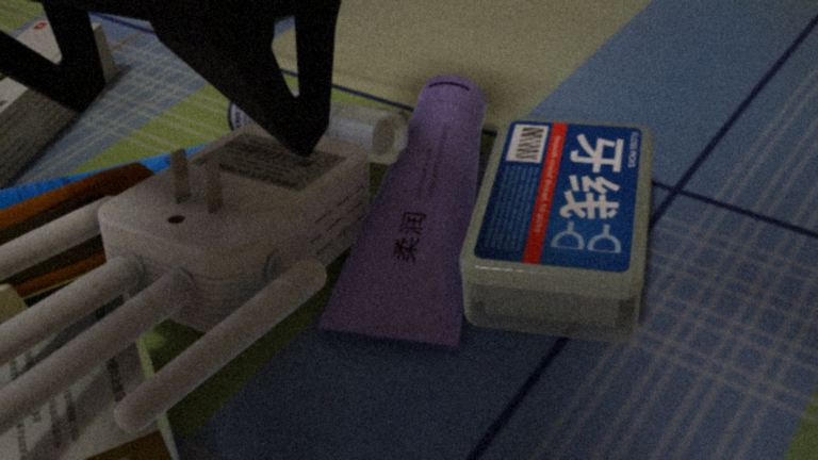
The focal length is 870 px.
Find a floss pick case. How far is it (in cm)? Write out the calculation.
Position in the image: (582, 245)
Endpoints: (470, 221), (647, 234)
Size in pixels = √((647 − 470)² + (234 − 221)²) = 177 px
Actual size ≈ 5.5 cm
Depth = focal length × actual size / size in pixels = 870 × 5.5 / 177 = 27.0 cm
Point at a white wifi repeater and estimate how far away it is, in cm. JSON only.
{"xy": [272, 232], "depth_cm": 26.3}
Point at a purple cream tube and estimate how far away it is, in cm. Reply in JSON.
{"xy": [438, 161], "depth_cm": 31.8}
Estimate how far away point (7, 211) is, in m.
0.299
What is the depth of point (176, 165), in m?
0.269
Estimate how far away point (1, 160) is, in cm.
36.8
